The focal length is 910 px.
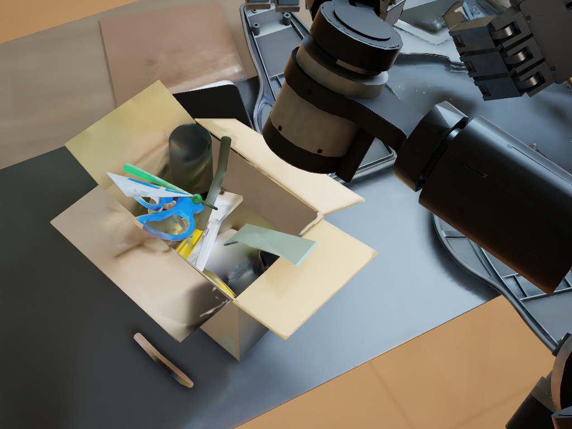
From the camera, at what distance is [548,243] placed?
0.562 m

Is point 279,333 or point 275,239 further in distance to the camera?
point 275,239

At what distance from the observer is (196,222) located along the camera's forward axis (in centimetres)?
94.1

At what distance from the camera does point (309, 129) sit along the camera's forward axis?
2.074 feet

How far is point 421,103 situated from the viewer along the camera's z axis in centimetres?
113.4

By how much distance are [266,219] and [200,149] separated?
4.50 inches

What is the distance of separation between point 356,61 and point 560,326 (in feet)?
1.510

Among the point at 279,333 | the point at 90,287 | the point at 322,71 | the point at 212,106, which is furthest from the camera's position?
the point at 212,106

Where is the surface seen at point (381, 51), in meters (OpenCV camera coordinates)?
(0.063, -0.108, 0.603)

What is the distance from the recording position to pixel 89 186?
103.2cm

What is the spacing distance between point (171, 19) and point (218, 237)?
37.9 cm

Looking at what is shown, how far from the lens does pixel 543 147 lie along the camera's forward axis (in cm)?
110.1

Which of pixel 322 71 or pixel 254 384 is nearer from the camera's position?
pixel 322 71

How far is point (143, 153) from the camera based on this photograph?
0.924 m

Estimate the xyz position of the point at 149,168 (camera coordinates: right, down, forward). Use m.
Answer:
(-0.139, -0.047, 0.933)

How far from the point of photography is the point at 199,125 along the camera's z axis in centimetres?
92.3
